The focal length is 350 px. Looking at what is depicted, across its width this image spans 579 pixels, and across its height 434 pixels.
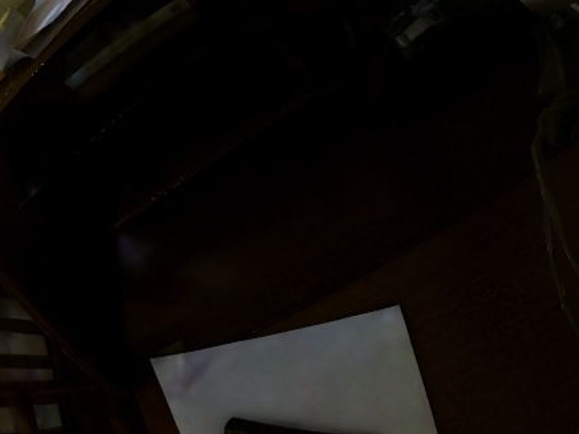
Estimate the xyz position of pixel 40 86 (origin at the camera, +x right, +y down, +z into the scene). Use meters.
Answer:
(-0.397, -0.223, 0.450)

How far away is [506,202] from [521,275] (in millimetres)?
76

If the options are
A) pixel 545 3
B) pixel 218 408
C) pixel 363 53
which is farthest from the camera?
pixel 218 408

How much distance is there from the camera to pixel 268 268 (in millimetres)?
381

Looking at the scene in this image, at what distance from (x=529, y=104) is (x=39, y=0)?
0.57 m

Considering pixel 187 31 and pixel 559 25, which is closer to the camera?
pixel 559 25

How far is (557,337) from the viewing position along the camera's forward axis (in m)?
0.27

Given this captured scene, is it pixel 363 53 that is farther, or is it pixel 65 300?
pixel 65 300

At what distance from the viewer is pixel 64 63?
44.3cm

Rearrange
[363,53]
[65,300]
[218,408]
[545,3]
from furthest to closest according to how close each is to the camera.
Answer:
[65,300], [218,408], [363,53], [545,3]

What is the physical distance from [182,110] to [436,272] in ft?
1.06

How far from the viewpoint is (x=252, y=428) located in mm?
314

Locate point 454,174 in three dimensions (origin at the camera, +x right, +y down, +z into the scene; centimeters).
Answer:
(17.6, -4.7, 35.0)

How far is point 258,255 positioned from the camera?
1.278ft

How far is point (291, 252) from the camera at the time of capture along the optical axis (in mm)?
379

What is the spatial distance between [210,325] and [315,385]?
0.448ft

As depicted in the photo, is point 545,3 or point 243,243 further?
point 243,243

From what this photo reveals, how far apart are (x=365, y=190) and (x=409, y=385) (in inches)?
8.08

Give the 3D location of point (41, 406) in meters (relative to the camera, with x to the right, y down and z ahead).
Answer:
(-0.646, 0.491, 0.670)

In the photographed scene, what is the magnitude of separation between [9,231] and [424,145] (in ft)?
1.62

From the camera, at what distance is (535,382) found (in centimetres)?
26.5

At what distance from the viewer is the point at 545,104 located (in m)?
0.16

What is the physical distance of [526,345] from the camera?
279 millimetres
